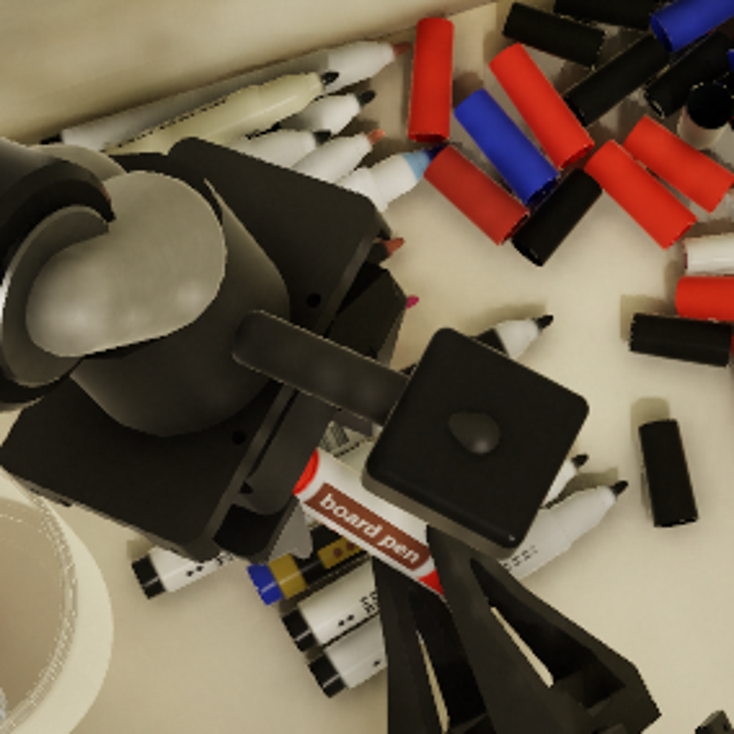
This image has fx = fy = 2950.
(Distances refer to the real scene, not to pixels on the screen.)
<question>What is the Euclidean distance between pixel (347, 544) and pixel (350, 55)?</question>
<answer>18.0 centimetres</answer>
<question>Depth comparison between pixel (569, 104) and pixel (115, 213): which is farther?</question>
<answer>Pixel (569, 104)</answer>
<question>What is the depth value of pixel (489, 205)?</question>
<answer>107.3 centimetres</answer>
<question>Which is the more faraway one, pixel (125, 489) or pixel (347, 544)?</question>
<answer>Pixel (347, 544)</answer>
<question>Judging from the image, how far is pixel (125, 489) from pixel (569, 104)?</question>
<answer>40.3 centimetres</answer>
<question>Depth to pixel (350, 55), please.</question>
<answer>108.4 centimetres</answer>
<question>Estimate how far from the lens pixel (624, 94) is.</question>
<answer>108.6 centimetres</answer>
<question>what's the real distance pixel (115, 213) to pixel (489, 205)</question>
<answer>41.9 centimetres</answer>
